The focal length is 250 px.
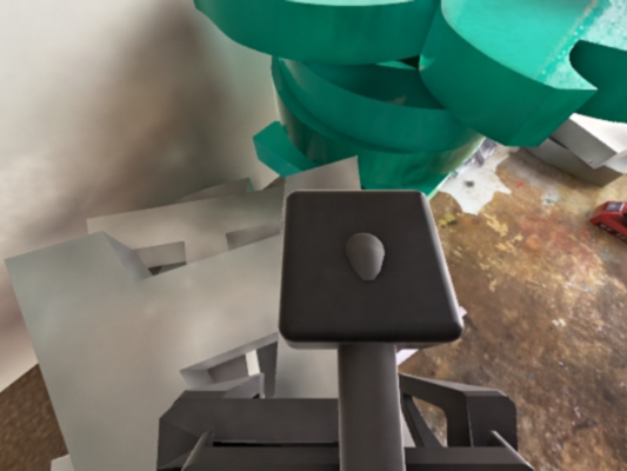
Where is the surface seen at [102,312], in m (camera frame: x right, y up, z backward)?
(-0.161, -0.059, -0.188)

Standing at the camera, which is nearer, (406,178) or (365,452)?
(365,452)

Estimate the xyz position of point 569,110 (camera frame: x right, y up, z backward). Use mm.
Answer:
(180, 88, -179)

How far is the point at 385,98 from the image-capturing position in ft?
0.772

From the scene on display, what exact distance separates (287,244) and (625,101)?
0.319 m

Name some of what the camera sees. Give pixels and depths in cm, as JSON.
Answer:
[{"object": "green letter", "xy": [355, 103], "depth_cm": 24.6}, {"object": "grey metal letter", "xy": [601, 176], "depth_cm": 61.1}]

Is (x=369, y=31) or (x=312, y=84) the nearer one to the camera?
(x=369, y=31)

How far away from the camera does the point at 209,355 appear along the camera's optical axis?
0.576 feet

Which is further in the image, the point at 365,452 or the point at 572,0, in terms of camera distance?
the point at 572,0

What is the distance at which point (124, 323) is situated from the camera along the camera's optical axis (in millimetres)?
185

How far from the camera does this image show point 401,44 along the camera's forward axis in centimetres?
25.1

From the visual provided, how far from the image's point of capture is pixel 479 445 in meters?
0.099

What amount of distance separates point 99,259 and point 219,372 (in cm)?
13.9

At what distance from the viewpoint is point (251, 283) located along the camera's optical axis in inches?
7.85

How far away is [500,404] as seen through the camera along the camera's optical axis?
0.328ft

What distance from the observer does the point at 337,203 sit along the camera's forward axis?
0.227ft

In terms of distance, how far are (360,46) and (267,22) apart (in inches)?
3.67

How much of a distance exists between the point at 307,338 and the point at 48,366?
0.228m
